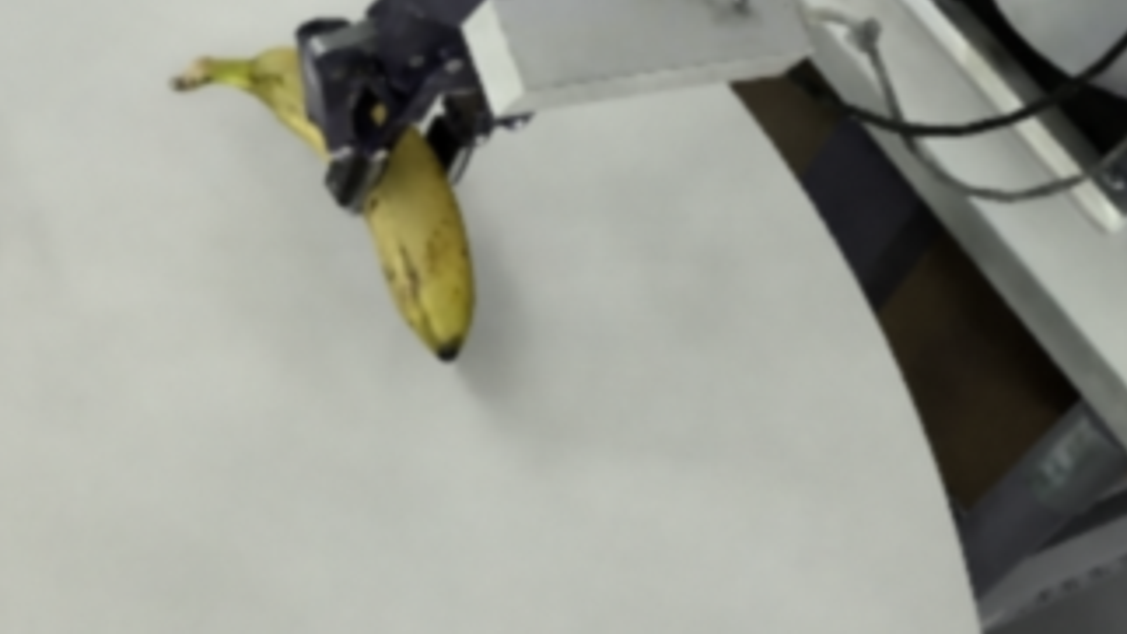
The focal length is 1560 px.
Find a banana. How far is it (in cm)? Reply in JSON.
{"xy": [404, 215], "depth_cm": 65.3}
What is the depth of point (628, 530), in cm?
65.7
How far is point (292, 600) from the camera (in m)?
0.584
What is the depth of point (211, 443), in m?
0.620
